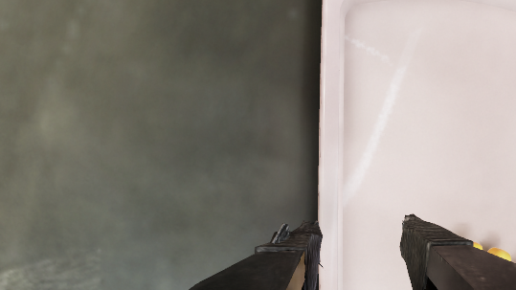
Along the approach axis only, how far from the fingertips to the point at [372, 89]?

0.061 m

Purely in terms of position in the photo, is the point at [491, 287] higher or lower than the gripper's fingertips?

lower

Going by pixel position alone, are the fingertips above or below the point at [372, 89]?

below

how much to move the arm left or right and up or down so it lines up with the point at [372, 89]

0.006 m right, 0.024 m up

